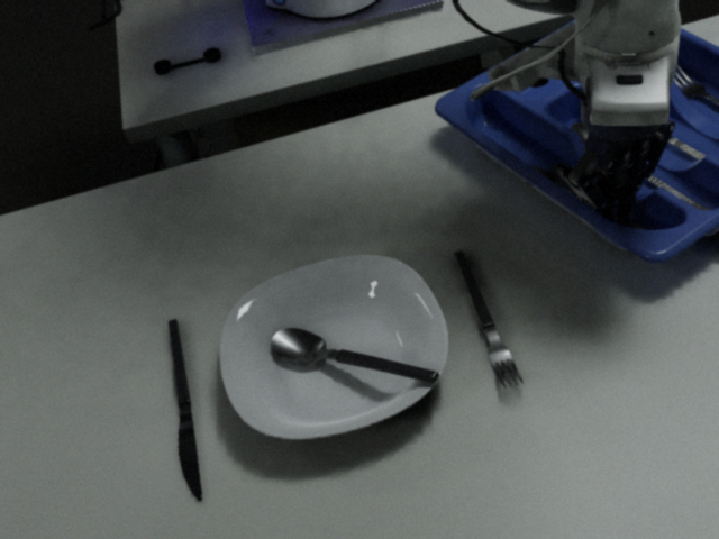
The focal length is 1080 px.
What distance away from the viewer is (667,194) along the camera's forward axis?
3.450 feet

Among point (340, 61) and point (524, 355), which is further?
point (340, 61)

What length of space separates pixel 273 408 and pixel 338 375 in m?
0.071

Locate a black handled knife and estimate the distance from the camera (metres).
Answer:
(184, 411), 1.026 metres

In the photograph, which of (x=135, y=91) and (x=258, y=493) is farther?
(x=135, y=91)

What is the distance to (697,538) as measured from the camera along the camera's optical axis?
85.3 cm

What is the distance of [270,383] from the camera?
1.029 meters

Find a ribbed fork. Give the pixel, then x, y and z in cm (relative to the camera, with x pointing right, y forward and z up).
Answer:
(692, 91), at (37.4, 121.5, 20.0)

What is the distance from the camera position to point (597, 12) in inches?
34.06

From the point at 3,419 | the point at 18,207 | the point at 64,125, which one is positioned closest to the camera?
the point at 3,419

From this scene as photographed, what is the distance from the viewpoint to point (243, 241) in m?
1.183

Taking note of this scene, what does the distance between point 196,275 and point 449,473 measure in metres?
0.379

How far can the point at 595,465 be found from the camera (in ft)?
2.998

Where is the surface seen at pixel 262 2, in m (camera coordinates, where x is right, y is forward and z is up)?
(-0.130, 1.444, 0.356)

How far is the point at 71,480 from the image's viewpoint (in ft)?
3.285

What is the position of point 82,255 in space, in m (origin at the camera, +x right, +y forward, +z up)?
(-0.311, 1.215, 0.016)

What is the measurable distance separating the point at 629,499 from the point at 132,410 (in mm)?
472

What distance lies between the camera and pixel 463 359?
1.017 metres

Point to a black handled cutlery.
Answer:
[306,354]

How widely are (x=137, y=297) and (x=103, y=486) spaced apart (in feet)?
0.772
